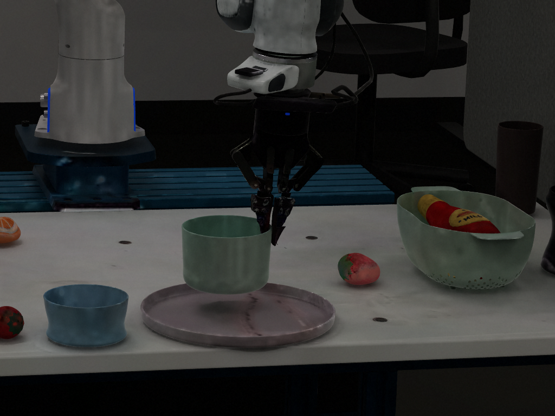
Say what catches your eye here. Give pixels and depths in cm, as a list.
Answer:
- red strawberry [363,267]: 314.7 cm
- tall dark brown cup [510,157]: 358.4 cm
- green mug [214,252]: 293.0 cm
- blue bowl [96,317]: 281.9 cm
- green colander [501,257]: 310.5 cm
- pink plate [271,326]: 293.9 cm

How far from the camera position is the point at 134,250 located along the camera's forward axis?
3.32 metres

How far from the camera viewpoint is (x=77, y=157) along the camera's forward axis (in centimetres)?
354.7

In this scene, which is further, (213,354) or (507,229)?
(507,229)

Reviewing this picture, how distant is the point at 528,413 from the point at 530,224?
50.06 inches

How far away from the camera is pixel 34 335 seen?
2.88m

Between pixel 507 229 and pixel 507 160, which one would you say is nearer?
pixel 507 229

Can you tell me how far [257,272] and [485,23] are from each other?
119.0cm

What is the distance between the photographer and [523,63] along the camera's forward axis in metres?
3.79

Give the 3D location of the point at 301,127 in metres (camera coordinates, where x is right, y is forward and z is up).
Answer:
(0.033, 2.931, 0.111)

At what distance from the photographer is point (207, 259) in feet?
9.63

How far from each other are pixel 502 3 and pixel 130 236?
2.992ft

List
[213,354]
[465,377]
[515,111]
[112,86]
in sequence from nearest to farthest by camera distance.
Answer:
[213,354], [112,86], [515,111], [465,377]

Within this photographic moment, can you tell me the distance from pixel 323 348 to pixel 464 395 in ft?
5.44

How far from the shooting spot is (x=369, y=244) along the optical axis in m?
3.40

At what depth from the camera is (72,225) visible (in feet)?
11.34

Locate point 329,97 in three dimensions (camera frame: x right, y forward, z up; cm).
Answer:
(7.2, 295.2, 15.2)

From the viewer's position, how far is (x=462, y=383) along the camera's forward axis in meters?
4.57
